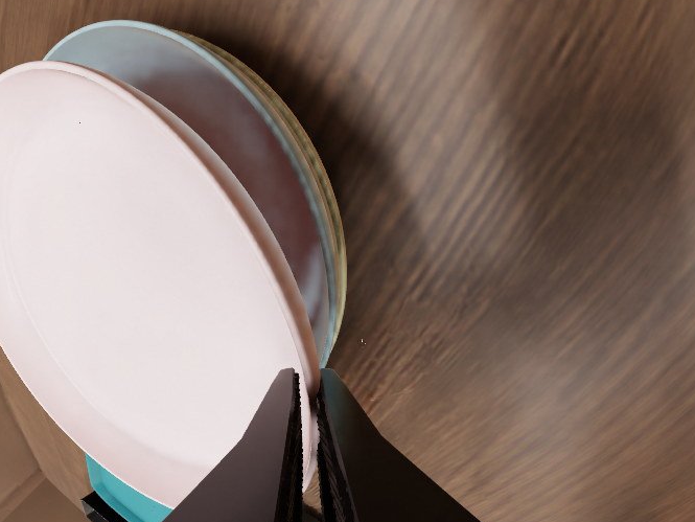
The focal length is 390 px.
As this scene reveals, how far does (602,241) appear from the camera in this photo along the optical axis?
0.377ft

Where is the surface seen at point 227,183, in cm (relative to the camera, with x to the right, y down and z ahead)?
(-2.2, -1.4, 6.9)

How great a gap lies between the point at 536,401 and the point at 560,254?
0.065m

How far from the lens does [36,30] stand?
5.79 inches

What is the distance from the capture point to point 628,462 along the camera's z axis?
141 mm

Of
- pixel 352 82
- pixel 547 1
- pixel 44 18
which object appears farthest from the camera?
pixel 44 18

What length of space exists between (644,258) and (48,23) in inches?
11.40

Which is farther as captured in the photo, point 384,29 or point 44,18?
point 44,18

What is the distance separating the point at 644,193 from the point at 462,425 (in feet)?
0.404

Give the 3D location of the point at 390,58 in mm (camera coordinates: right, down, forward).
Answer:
(15, -64, 115)

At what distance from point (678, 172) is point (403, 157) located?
0.311 ft

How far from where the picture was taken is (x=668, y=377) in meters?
0.121

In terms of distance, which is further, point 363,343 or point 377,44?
point 363,343

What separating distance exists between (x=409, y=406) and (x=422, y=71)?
138mm

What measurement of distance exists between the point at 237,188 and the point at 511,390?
0.446 ft

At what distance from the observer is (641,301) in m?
0.116

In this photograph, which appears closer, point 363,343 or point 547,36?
point 547,36

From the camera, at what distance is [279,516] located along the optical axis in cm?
4.0

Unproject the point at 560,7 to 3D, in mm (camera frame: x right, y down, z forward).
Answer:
(66, -76, 90)

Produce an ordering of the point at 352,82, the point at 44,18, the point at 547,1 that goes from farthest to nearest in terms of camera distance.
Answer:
1. the point at 44,18
2. the point at 352,82
3. the point at 547,1

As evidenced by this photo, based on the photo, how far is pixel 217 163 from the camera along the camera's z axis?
7.1cm

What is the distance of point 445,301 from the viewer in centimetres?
14.4

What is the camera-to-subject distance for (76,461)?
1.524 ft
